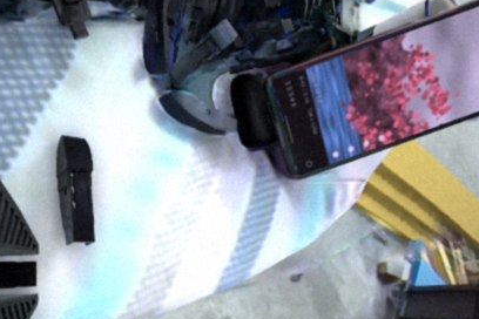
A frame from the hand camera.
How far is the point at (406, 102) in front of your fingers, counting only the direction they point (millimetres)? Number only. 126
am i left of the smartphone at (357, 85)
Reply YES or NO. YES
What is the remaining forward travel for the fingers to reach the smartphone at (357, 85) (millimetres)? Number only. 115
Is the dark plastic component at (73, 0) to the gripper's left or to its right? right
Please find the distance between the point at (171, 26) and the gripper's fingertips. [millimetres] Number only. 162
